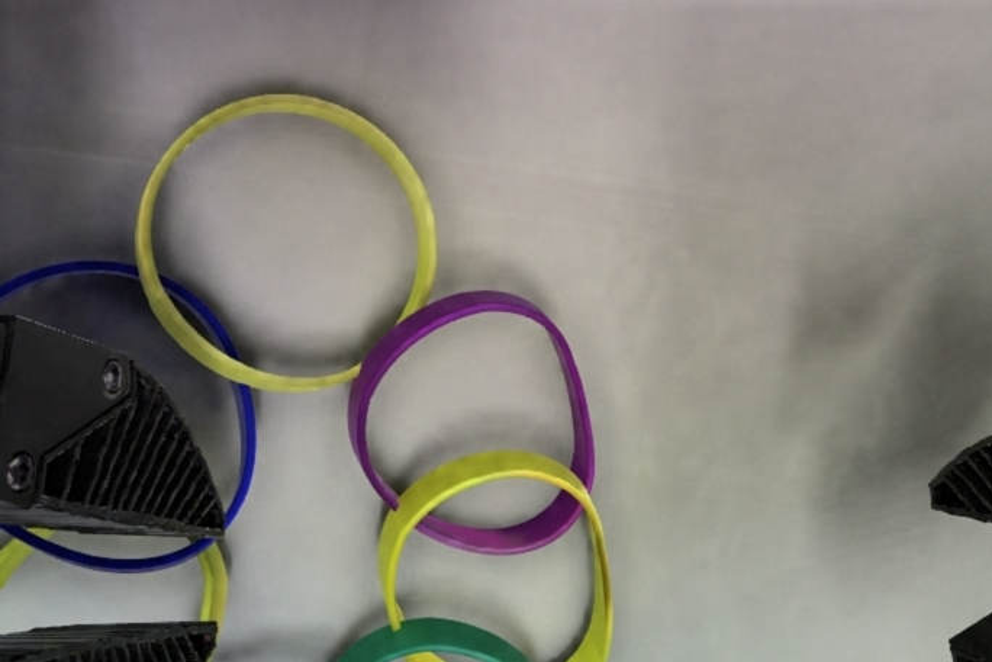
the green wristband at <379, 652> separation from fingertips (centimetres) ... 6.3
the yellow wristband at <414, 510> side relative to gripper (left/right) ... right
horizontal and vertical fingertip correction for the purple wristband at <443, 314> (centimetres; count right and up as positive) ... 5.1, 5.7
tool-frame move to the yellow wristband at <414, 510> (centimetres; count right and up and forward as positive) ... 4.1, 1.6, 3.9
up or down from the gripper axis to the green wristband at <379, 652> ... down
